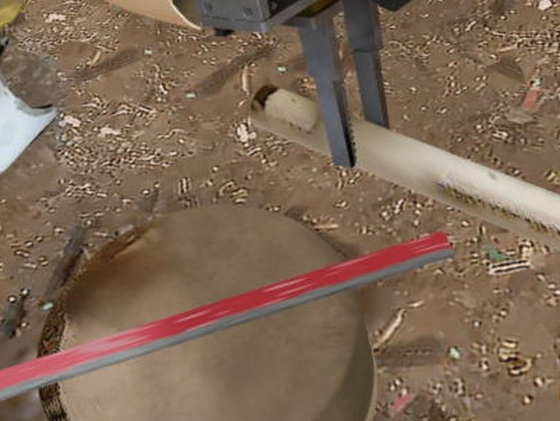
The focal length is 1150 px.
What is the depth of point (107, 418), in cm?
59.3
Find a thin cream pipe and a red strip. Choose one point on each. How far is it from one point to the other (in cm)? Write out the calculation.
Thin cream pipe: pixel (532, 215), depth: about 58.2 cm
Red strip: pixel (137, 345), depth: about 61.6 cm
Gap across the image: about 21.7 cm
Depth gap = 61.6 - 58.2 = 3.4 cm
Total distance = sqrt(gap across the image^2 + depth gap^2) = sqrt(21.7^2 + 3.4^2) = 22.0 cm
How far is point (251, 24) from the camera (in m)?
0.543
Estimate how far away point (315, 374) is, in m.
0.592
